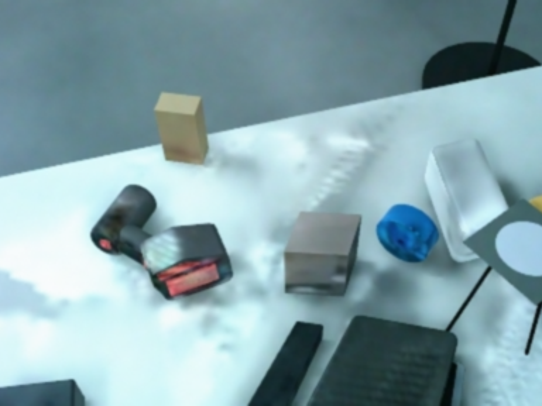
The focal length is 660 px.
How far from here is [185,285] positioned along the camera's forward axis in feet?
2.88

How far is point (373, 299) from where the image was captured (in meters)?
0.89

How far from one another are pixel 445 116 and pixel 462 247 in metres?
0.31

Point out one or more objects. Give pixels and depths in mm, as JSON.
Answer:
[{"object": "cordless drill", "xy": [203, 250], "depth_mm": 857}, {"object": "grey square panel", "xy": [537, 243], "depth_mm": 788}, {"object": "small tan carton", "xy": [177, 123], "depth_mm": 992}, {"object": "greyish-beige box", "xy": [335, 241], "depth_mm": 832}]

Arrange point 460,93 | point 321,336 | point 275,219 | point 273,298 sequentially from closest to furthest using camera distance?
point 321,336, point 273,298, point 275,219, point 460,93

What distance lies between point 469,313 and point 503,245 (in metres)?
0.13

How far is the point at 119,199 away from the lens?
945mm

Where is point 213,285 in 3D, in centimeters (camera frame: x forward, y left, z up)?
(90.8, 7.8, -11.3)

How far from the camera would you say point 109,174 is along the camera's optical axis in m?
1.05

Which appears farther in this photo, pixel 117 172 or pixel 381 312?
pixel 117 172

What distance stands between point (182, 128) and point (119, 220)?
0.17 m

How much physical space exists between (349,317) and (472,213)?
0.707ft

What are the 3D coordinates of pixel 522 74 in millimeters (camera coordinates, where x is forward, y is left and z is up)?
(1176, -452, 232)

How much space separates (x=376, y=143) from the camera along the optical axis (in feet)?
3.53

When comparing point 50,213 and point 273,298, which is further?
point 50,213

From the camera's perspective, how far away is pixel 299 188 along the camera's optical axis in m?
1.02

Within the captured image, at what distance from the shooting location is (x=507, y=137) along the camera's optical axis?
1077 millimetres

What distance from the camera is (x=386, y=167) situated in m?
1.04
